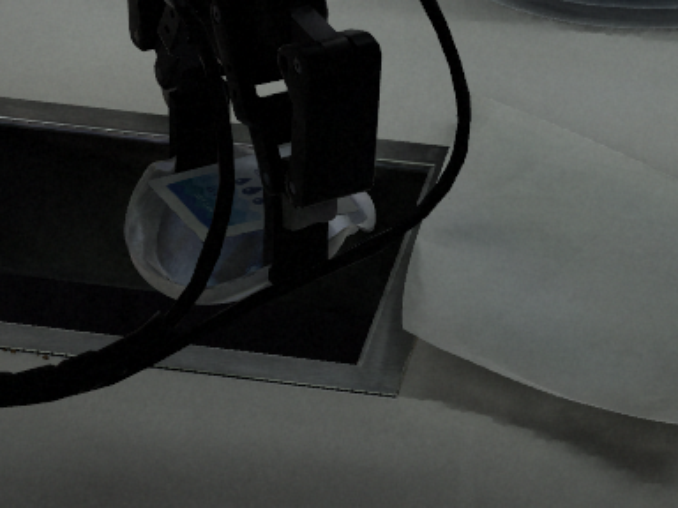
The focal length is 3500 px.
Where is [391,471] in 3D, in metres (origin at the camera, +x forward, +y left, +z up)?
(1.256, -0.019, -0.078)

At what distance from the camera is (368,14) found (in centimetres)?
155.7

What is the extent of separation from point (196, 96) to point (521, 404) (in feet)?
0.572

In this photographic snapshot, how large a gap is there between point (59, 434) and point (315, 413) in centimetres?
9.5

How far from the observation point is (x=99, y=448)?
4.153ft

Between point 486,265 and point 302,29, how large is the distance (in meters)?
0.246

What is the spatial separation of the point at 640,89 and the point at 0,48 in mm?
279

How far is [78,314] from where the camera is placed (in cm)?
176.1

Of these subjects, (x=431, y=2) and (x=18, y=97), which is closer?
(x=431, y=2)

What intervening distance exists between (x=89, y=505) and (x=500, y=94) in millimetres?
342

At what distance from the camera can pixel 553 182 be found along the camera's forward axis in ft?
4.615

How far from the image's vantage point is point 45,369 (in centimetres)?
102.5

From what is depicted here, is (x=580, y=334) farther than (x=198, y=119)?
Yes

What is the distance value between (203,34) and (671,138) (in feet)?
1.578

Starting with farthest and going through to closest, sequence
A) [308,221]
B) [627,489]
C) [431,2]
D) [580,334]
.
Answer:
[580,334]
[627,489]
[308,221]
[431,2]

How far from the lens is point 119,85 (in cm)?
149.9

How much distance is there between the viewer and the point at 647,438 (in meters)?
1.276

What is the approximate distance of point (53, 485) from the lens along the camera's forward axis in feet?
4.087

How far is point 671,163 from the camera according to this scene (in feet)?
4.749

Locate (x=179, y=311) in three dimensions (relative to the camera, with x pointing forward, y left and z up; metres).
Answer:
(1.014, 0.046, -0.017)

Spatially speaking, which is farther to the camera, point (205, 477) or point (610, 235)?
point (610, 235)

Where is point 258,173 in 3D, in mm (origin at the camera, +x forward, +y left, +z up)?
(1219, 28, 28)

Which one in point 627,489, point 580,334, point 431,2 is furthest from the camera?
point 580,334
